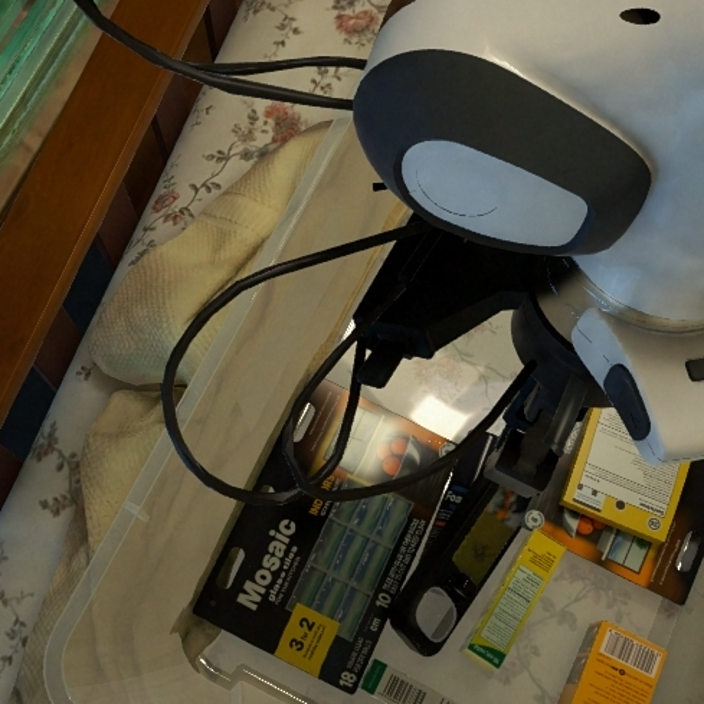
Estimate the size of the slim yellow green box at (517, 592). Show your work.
Real size ~ 10.4 cm
Endpoints: (476, 663), (549, 537)
Apparent size = sqrt((549 - 476)**2 + (663 - 537)**2) = 146 px
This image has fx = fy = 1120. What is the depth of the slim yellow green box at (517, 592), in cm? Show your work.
Distance = focal length * real size / apparent size = 1120 * 10.4 / 146 = 79.8 cm
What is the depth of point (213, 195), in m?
0.955
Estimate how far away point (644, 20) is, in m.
0.368
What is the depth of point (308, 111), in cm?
97.8
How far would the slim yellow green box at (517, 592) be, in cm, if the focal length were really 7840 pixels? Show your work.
Distance = focal length * real size / apparent size = 7840 * 10.4 / 146 = 558.5 cm
